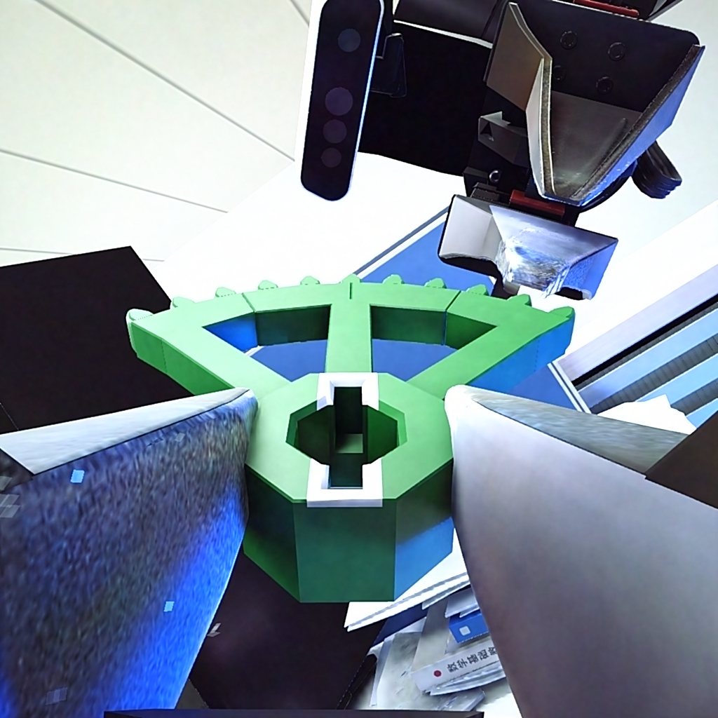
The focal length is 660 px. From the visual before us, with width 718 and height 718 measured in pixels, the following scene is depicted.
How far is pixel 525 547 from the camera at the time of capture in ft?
0.207

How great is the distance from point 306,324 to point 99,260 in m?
0.782

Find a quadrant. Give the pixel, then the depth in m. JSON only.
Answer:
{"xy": [286, 443], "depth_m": 0.088}

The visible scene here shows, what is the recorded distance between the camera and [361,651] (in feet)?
2.615

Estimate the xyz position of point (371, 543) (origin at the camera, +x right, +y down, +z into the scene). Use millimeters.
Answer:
(2, 23, 82)

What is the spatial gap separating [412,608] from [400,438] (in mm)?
886

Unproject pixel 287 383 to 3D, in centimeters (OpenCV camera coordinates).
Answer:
(-1.2, 0.4, 10.5)

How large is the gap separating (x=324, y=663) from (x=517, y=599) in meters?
0.754

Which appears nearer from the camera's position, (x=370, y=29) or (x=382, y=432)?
(x=382, y=432)

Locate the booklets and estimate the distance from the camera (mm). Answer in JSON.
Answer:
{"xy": [493, 674], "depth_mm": 637}

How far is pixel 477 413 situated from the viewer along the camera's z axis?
0.076 metres

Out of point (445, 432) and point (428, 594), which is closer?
point (445, 432)

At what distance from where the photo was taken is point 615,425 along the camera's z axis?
62 mm

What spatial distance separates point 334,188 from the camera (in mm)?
259

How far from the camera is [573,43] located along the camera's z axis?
0.204 m

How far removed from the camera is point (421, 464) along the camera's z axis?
0.276 feet

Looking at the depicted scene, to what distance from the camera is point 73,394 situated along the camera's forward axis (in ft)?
2.283

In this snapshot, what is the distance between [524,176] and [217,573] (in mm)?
212
